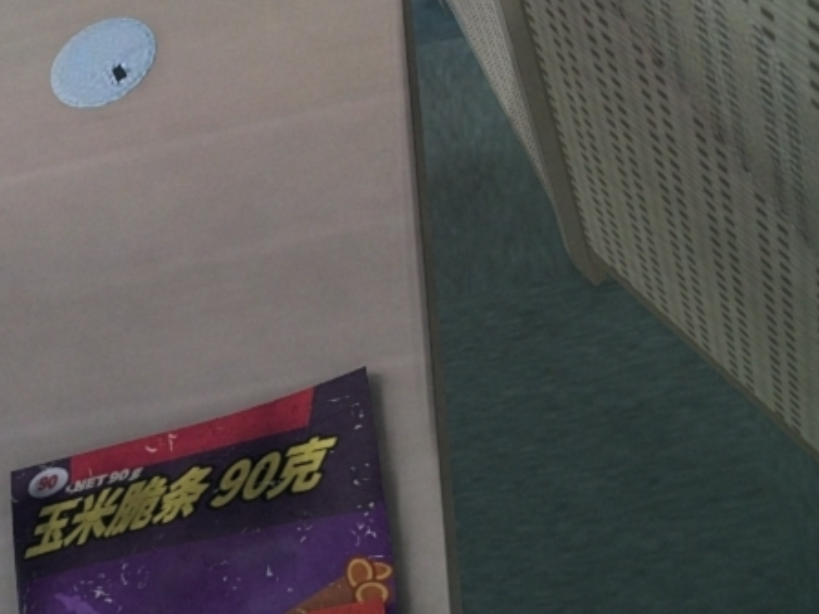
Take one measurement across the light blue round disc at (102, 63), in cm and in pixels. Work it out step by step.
True size ≈ 7.3 cm
Edge pixels: (64, 102), (142, 23)
Size in pixels = √((142 - 64)² + (102 - 23)²) = 111 px
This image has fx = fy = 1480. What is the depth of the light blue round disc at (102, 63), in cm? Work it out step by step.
Distance = focal length × true size / size in pixels = 1480 × 7.3 / 111 = 97.3 cm
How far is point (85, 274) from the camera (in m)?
0.87
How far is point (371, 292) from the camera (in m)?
0.80
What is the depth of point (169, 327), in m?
0.83
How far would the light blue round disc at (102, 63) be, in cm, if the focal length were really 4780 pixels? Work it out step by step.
Distance = focal length × true size / size in pixels = 4780 × 7.3 / 111 = 314.4 cm
